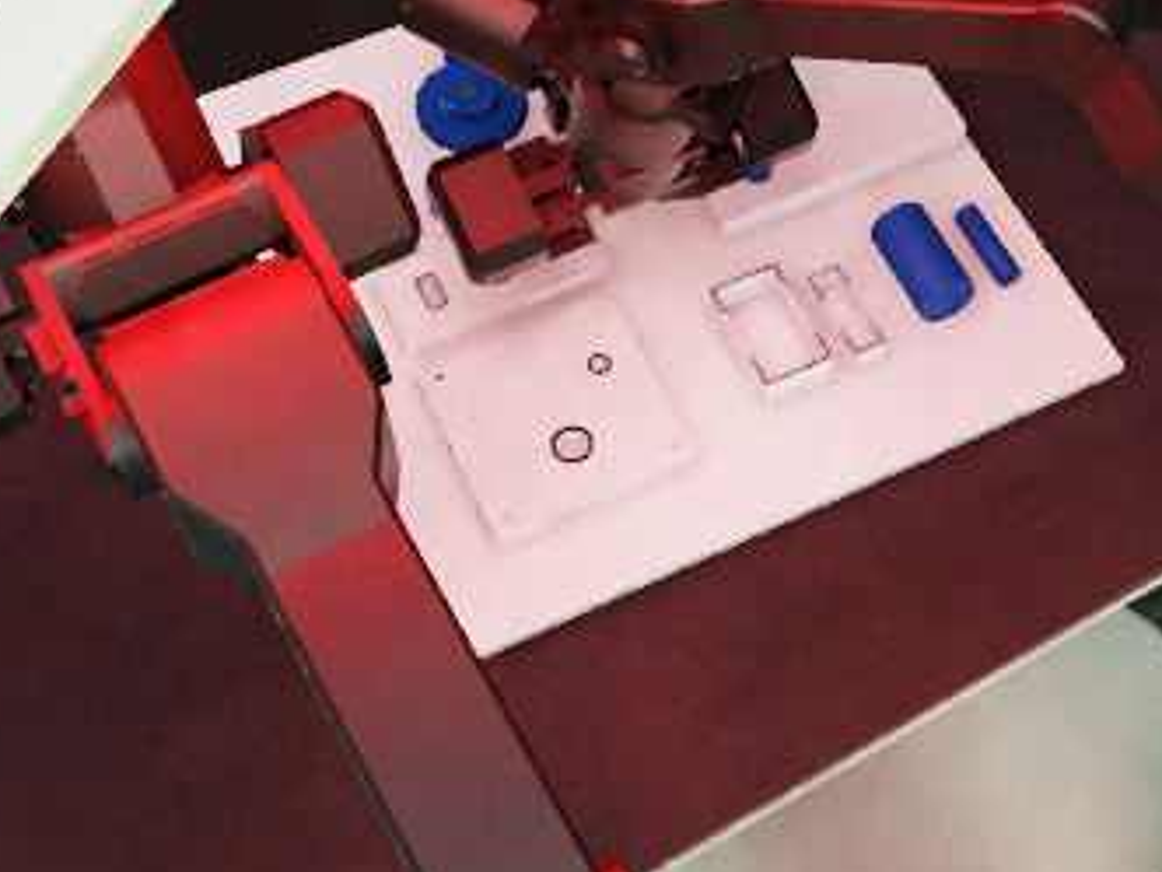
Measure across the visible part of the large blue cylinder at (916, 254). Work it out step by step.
Physical size: about 6.6 cm
Endpoints: (887, 210), (955, 312)
Size in pixels = sqrt((955 - 887)^2 + (312 - 210)^2) = 123 px
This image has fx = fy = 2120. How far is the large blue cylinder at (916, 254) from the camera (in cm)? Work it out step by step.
Distance from the camera = focal length * physical size / size in pixels = 2120 * 6.6 / 123 = 113.8 cm
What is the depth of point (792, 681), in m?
1.02
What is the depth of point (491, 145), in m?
1.01
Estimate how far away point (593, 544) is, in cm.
105.1
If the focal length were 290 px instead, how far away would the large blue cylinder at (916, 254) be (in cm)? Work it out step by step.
Distance from the camera = focal length * physical size / size in pixels = 290 * 6.6 / 123 = 15.6 cm
